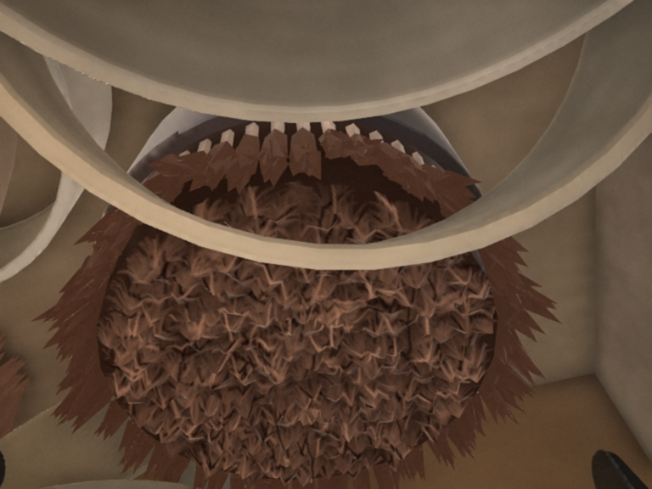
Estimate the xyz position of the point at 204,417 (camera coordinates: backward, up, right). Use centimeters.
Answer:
(-10.3, -3.4, -2.4)

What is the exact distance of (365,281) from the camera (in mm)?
87

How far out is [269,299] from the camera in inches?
3.54

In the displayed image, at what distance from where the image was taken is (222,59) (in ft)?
0.207

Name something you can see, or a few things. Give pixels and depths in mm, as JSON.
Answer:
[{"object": "ring", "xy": [576, 154], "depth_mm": 62}]

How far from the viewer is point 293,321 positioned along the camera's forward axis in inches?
3.65

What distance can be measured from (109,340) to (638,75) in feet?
0.290

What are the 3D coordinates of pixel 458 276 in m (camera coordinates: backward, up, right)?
(-0.089, -0.005, 0.023)

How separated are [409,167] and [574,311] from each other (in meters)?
0.110

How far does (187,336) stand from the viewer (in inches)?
3.54

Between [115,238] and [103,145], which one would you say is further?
[103,145]

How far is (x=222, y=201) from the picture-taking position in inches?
3.14

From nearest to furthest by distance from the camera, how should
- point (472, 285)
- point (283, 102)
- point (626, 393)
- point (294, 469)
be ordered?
point (283, 102) < point (472, 285) < point (294, 469) < point (626, 393)

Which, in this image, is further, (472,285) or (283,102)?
(472,285)

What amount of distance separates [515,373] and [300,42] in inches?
3.12

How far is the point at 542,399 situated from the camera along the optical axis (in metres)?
0.179

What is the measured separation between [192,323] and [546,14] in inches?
2.77

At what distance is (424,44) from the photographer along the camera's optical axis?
0.224 feet
